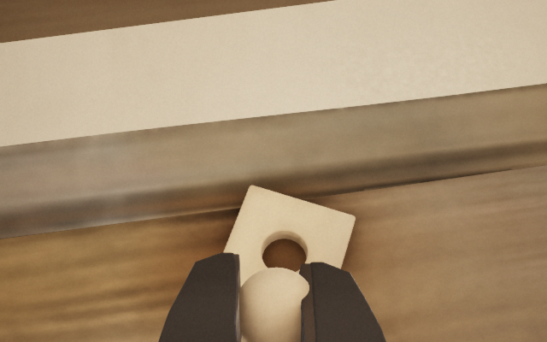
<question>What's the 3D distance pixel (532, 277) to pixel (426, 208)? A rough figure will do.</question>
<answer>5 cm</answer>
<question>Need depth of pixel (532, 277) from the camera. A rough figure will do.</question>
<answer>Estimated at 23 cm.</answer>
<question>What distance separates pixel (258, 120) from the camera? A rough figure will do.</question>
<answer>The camera is 27 cm from pixel (258, 120).</answer>
